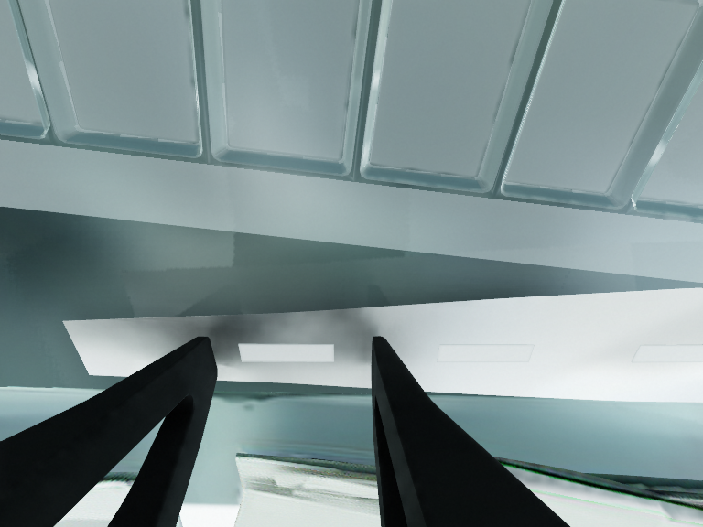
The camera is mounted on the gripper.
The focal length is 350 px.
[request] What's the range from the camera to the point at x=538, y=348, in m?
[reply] 0.099 meters
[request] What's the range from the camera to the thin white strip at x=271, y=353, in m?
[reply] 0.098 meters
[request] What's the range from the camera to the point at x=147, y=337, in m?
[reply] 0.096 meters
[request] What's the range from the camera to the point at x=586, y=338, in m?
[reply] 0.097 meters
